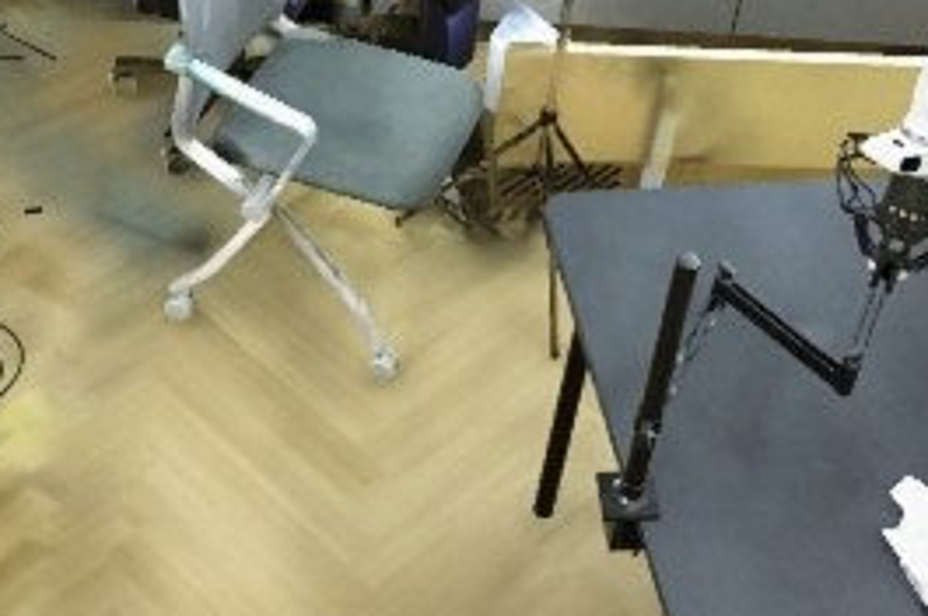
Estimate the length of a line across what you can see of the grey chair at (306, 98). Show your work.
Physical size ~ 59.8 cm
Edges: (165, 57), (465, 146)
Size in pixels = sqrt((465 - 165)**2 + (146 - 57)**2) = 313 px
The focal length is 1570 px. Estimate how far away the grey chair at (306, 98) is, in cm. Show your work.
Distance = focal length * physical size / size in pixels = 1570 * 59.8 / 313 = 300.0 cm
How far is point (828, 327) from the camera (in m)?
2.363
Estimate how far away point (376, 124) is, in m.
3.028
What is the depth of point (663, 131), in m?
3.467
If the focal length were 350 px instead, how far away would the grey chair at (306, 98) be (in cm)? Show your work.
Distance = focal length * physical size / size in pixels = 350 * 59.8 / 313 = 66.9 cm
